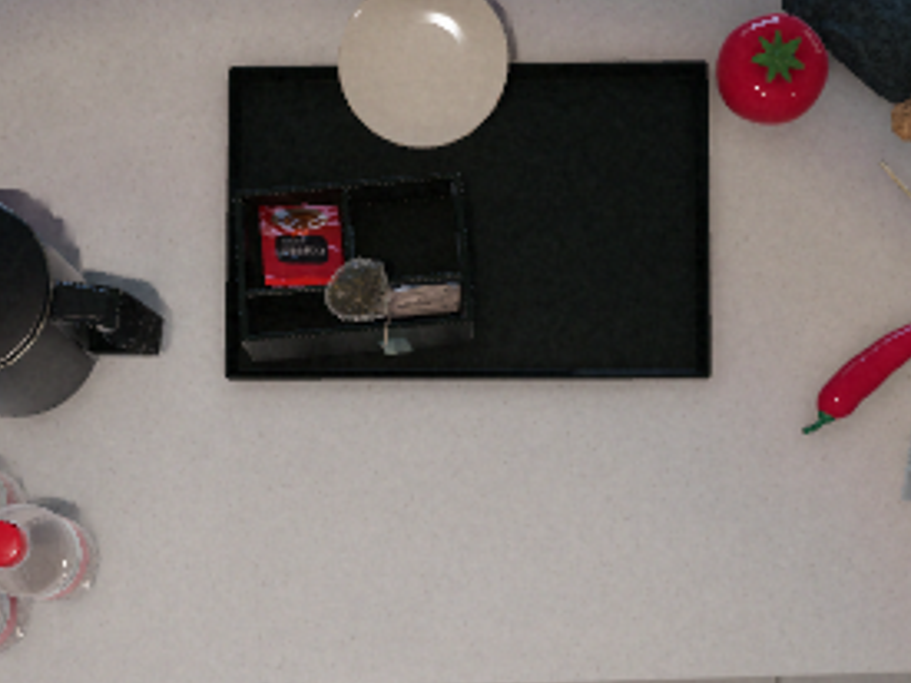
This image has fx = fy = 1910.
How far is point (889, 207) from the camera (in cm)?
140.3
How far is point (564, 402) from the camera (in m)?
1.406
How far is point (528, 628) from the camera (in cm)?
139.3
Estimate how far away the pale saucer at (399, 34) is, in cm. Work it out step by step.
Real size ≈ 11.7 cm
Edges: (337, 59), (506, 59)
Size in pixels = 506 − 337 = 169 px
Distance from the camera = focal length × real size ÷ size in pixels = 1910 × 11.7 ÷ 169 = 132.2 cm
